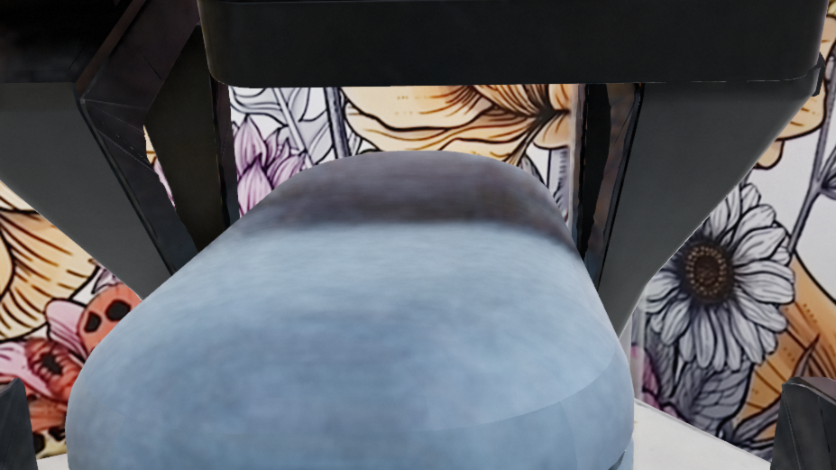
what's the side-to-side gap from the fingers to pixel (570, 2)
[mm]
right 18
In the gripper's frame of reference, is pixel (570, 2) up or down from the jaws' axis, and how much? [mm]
up 46
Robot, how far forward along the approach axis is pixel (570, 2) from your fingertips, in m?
0.015
